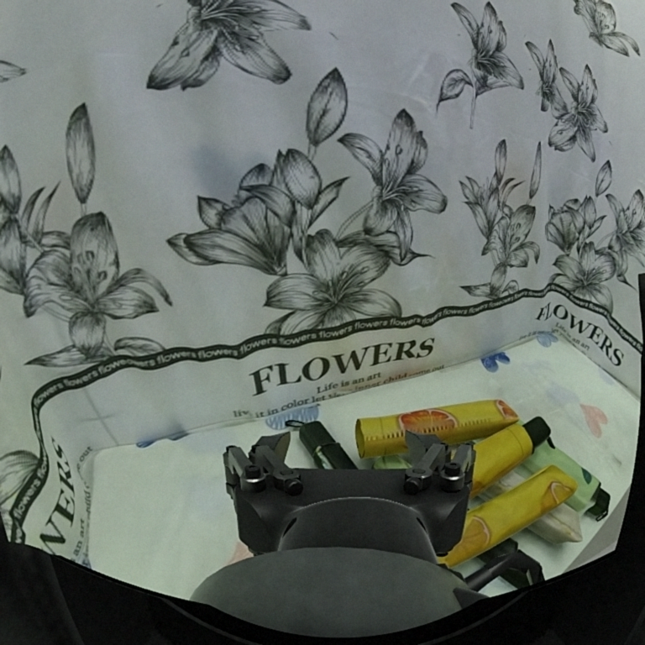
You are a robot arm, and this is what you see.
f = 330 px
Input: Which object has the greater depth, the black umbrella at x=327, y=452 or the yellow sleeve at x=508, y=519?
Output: The black umbrella is deeper.
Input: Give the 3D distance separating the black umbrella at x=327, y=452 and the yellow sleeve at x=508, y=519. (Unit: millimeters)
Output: Roughly 228 millimeters.
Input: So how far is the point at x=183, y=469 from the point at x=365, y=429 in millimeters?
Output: Around 255 millimeters.
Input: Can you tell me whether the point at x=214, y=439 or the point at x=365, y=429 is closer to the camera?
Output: Looks like the point at x=365, y=429.
